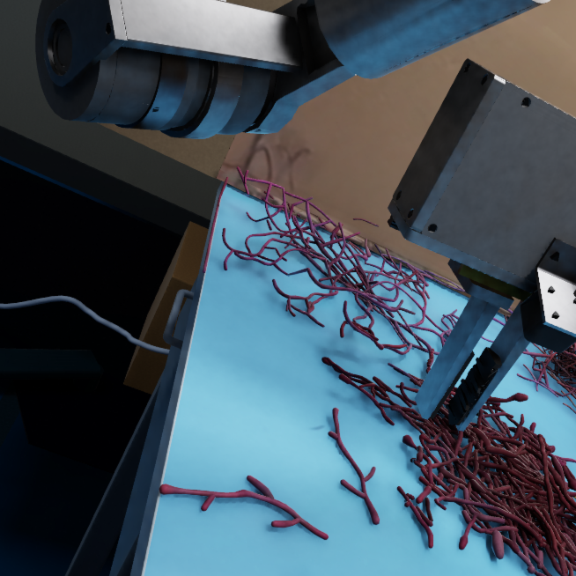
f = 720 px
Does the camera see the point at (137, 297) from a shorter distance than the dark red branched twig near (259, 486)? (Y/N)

N

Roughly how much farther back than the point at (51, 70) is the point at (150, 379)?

The point at (150, 379) is 121.6 centimeters farther back.

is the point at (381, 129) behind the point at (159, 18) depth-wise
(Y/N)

Y

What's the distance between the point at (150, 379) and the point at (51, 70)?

About 127.2 centimeters, straight-line.

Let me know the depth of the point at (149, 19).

38.3 centimeters, roughly.

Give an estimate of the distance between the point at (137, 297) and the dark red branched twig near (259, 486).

My estimate is 170.2 centimeters.

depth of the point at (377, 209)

That's 76.6 centimeters.

